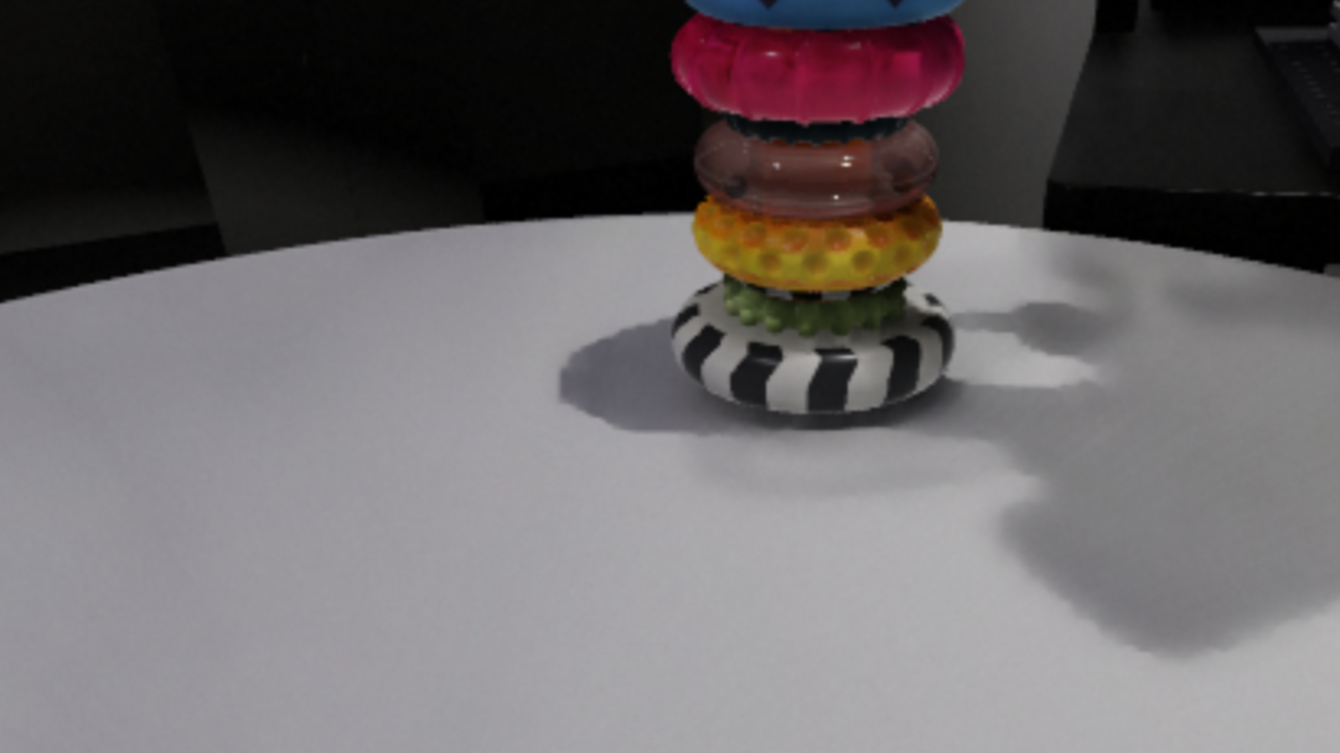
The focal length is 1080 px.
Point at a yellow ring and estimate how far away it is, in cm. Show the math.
Pixel: (875, 249)
Opposite edges: (695, 242), (938, 242)
Size in pixels = 938 - 695 = 243 px
Actual size: about 8.3 cm
Distance from the camera = focal length * actual size / size in pixels = 1080 * 8.3 / 243 = 36.9 cm
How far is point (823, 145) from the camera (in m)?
0.355
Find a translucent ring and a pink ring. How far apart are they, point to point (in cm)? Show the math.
Translucent ring: pixel (823, 187), depth: about 34.0 cm
Pink ring: pixel (728, 53), depth: about 32.6 cm
Gap across the image: about 4.7 cm
Depth gap = 34.0 - 32.6 = 1.4 cm
Distance = sqrt(gap across the image^2 + depth gap^2) = sqrt(4.7^2 + 1.4^2) = 4.9 cm
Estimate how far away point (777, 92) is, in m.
0.322
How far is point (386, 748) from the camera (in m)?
0.246
